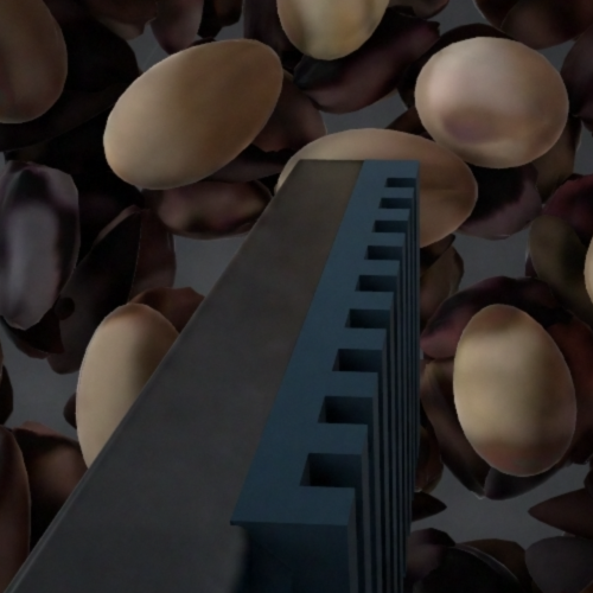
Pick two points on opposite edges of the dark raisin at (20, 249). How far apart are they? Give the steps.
True size ~ 1.6 cm
Edge pixels: (4, 317), (42, 165)
Size in pixels = sqrt((42 - 4)**2 + (317 - 165)**2) = 157 px
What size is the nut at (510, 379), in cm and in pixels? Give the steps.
True size ~ 1.6 cm
Edge pixels: (491, 305), (534, 474)
Size in pixels = sqrt((534 - 491)**2 + (474 - 305)**2) = 174 px
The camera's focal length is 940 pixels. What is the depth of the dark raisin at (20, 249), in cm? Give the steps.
Distance = focal length * true size / size in pixels = 940 * 1.6 / 157 = 9.6 cm
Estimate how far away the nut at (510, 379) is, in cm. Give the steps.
Distance = focal length * true size / size in pixels = 940 * 1.6 / 174 = 8.6 cm
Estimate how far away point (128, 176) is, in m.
0.094
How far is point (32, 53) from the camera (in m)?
0.093
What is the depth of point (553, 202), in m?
0.101
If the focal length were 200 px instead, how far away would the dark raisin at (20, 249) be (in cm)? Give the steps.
Distance = focal length * true size / size in pixels = 200 * 1.6 / 157 = 2.0 cm
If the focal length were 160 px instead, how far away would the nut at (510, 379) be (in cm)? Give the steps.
Distance = focal length * true size / size in pixels = 160 * 1.6 / 174 = 1.5 cm
